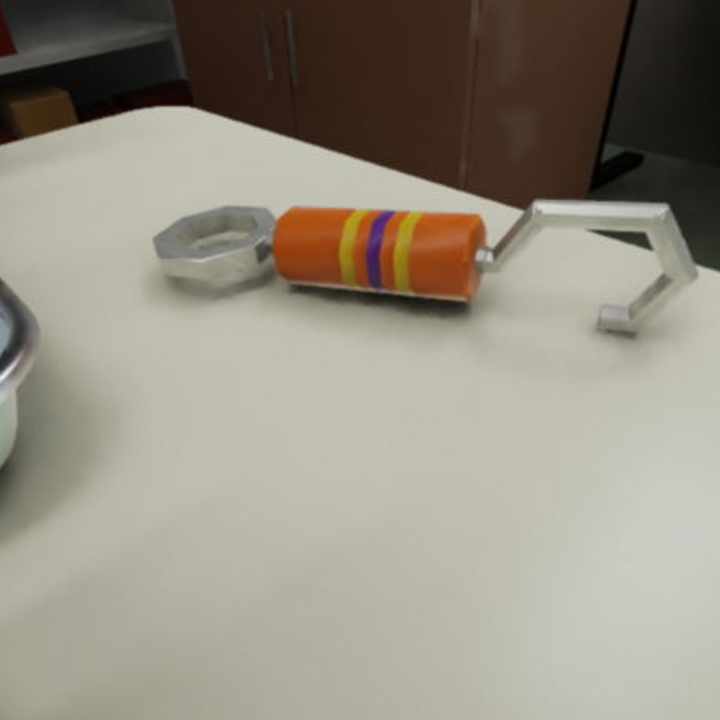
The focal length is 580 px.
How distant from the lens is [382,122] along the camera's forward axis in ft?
4.100

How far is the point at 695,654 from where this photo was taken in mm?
66

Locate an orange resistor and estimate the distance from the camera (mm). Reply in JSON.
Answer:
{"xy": [303, 243], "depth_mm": 126}

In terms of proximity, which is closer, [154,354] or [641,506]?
[641,506]

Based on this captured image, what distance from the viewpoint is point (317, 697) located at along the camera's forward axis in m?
0.063

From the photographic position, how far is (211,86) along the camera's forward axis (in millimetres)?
1685

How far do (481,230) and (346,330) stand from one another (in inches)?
1.31

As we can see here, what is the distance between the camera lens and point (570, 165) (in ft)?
4.624

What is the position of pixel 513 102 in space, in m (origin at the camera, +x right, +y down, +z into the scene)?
(0.288, -0.486, 1.168)

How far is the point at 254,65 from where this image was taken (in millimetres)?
1495

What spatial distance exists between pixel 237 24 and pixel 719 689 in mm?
1686

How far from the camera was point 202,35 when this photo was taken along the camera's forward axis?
5.289 feet

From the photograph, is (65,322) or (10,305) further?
(65,322)

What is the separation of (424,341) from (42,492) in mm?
74

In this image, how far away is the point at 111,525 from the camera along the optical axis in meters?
0.083

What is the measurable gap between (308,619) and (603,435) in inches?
2.19

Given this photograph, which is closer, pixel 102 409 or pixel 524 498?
pixel 524 498

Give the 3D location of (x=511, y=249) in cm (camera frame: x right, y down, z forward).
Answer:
(2.9, -2.1, 11.4)
